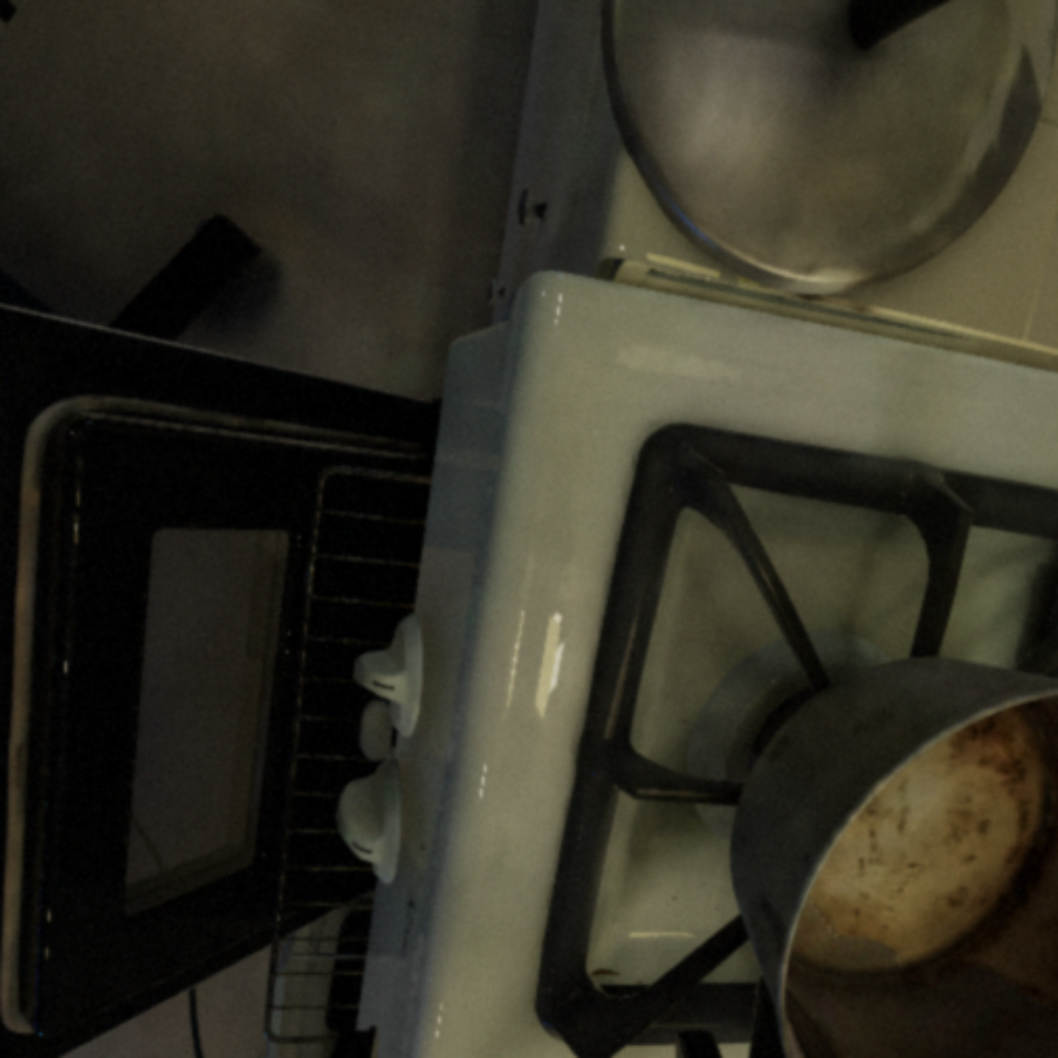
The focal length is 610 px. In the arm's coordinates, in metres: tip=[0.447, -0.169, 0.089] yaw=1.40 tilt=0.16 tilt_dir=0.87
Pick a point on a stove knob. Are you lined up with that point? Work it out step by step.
Stove knob: pixel (357, 821)
Going straight down, the gripper lands at: (483, 744)
Offset right in the image ≈ -0.057 m
Offset up in the image ≈ -0.064 m
Image right, in the arm's axes = (cos(yaw), sin(yaw)) = (cos(1.40), sin(1.40)) = (0.170, 0.985)
Image up, in the arm's axes = (-sin(yaw), cos(yaw)) = (-0.985, 0.170)
Move = offset right × image right + offset up × image up = -0.057 × (0.170, 0.985) + (-0.064) × (-0.985, 0.170) = (0.053, -0.067) m
New position = tip + move = (0.447, -0.169) + (0.053, -0.067) = (0.500, -0.236) m
Distance to move = √(0.053² + (-0.067)²) = 0.085 m
Lined up (within 0.02 m)? 0.085 ≥ 0.02, so no
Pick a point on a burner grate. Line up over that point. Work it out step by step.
Burner grate: pixel (668, 474)
Going straight down, the gripper lands at: (483, 744)
Offset right in the image ≈ 0.067 m
Offset up in the image ≈ 0.105 m
Image right, in the arm's axes = (cos(yaw), sin(yaw)) = (cos(1.40), sin(1.40)) = (0.170, 0.985)
Image up, in the arm's axes = (-sin(yaw), cos(yaw)) = (-0.985, 0.170)
Move = offset right × image right + offset up × image up = 0.067 × (0.170, 0.985) + 0.105 × (-0.985, 0.170) = (-0.092, 0.084) m
New position = tip + move = (0.447, -0.169) + (-0.092, 0.084) = (0.355, -0.085) m
Distance to move = √((-0.092)² + 0.084²) = 0.125 m
Lined up already (within 0.02 m)? 0.125 ≥ 0.02, so no
